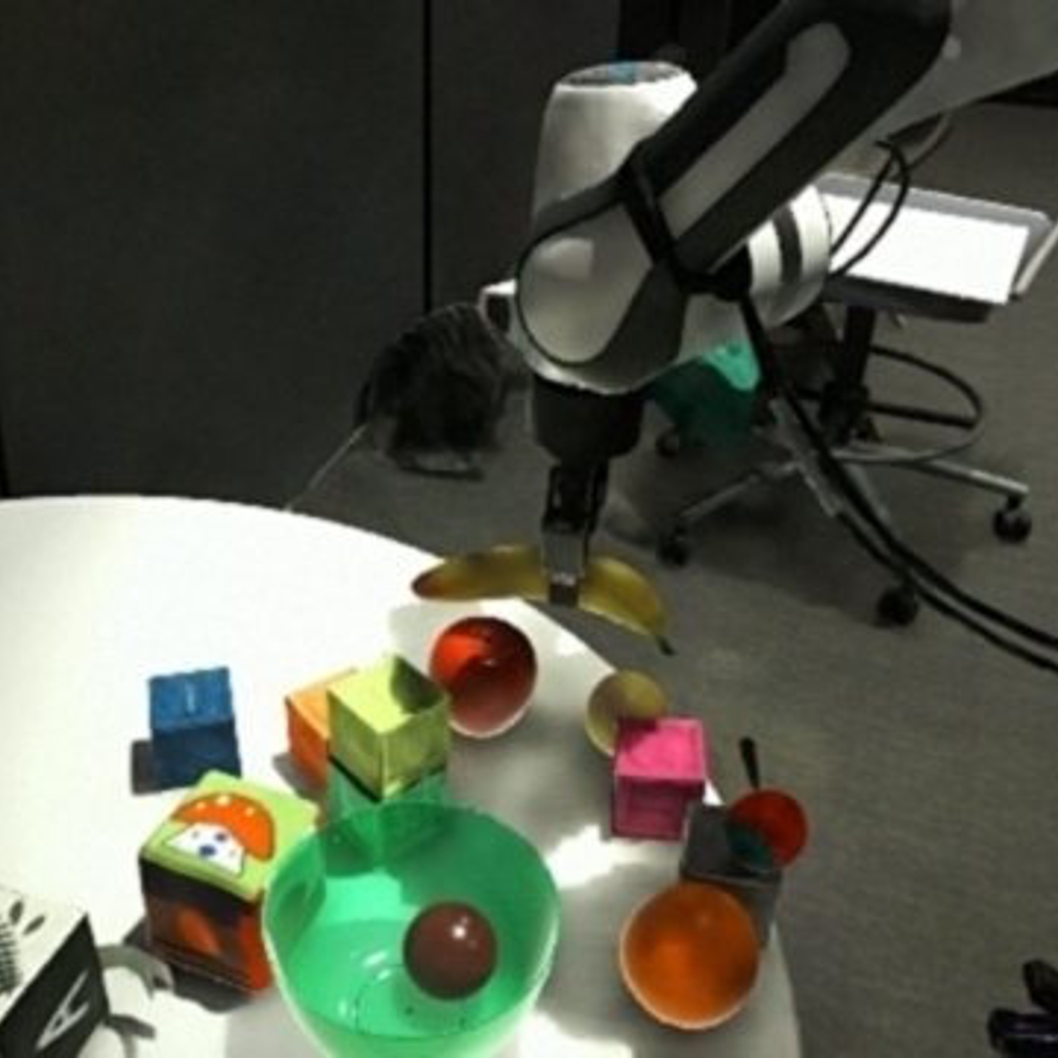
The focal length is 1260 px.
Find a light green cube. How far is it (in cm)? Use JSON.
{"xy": [395, 747], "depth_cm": 73.8}
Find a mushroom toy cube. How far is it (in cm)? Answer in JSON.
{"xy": [216, 850], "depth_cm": 67.6}
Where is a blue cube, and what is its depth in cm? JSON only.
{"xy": [204, 706], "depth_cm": 82.2}
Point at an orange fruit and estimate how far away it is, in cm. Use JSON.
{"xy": [700, 965], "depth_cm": 63.9}
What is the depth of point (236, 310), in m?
2.134
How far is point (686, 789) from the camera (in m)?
0.770
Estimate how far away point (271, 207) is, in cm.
217.8
